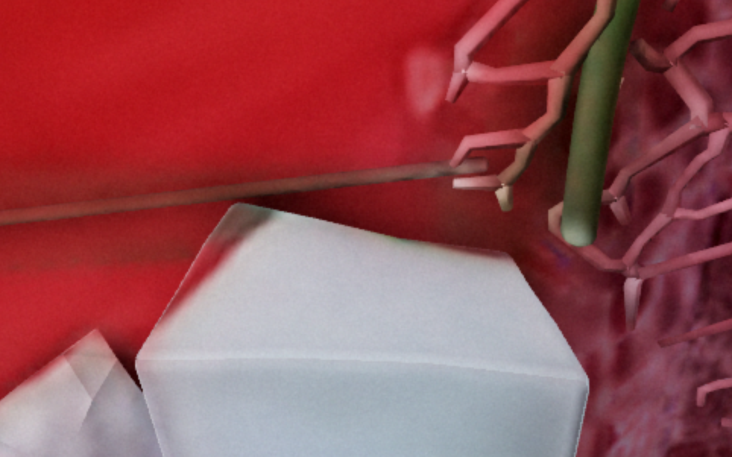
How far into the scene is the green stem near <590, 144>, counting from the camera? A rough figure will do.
Around 9 centimetres.
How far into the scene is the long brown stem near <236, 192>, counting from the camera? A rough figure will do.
Around 11 centimetres.
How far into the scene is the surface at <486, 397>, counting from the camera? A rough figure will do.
Around 7 centimetres.
